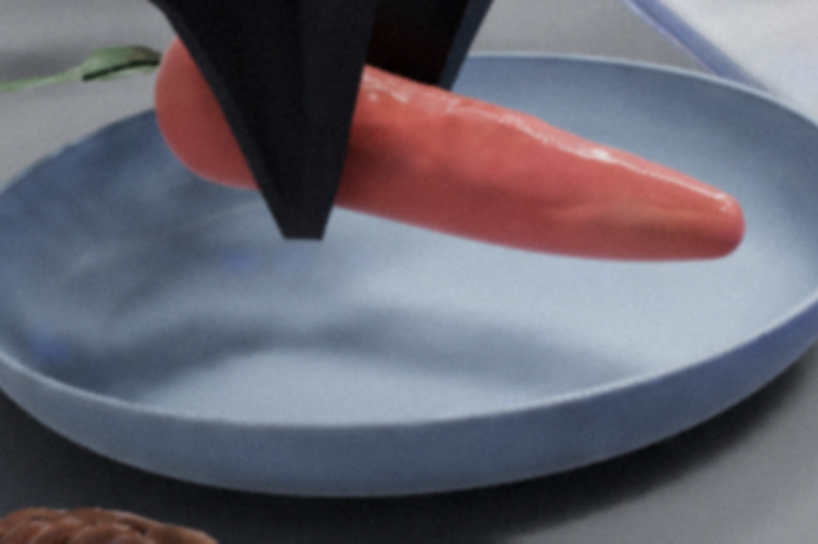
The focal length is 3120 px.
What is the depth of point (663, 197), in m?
0.615
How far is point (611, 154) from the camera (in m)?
0.624
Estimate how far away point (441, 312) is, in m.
0.671
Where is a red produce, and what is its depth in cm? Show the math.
Position in the image: (484, 154)
Endpoints: (529, 252), (560, 128)
Apparent span = √((560 − 529)² + (252 − 128)²) = 128 px
Real span ≈ 2.6 cm
Distance = focal length × real span ÷ apparent span = 3120 × 2.6 ÷ 128 = 63.4 cm
